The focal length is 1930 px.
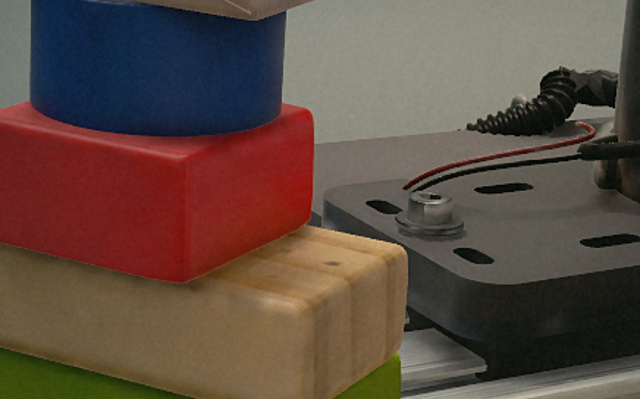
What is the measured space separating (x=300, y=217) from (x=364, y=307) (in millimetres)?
17

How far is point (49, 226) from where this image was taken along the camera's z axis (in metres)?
0.227

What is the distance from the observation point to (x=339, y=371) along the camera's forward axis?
22.9 cm

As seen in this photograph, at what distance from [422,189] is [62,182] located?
22.1 centimetres

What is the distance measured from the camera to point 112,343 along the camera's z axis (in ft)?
0.755

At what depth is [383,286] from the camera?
0.235 metres

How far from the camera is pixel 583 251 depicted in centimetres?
41.0

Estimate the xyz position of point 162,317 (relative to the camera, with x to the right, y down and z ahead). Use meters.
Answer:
(-0.018, 0.014, 0.226)

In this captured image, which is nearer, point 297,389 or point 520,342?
point 297,389

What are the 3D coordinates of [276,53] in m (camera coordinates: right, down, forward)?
(-0.005, -0.017, 0.230)

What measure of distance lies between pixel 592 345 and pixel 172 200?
211 millimetres

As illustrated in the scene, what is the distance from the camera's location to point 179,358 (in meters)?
0.226

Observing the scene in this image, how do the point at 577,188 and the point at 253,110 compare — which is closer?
the point at 253,110

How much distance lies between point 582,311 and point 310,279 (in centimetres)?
18.3

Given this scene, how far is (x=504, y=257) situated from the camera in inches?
15.90

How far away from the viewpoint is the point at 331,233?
243mm
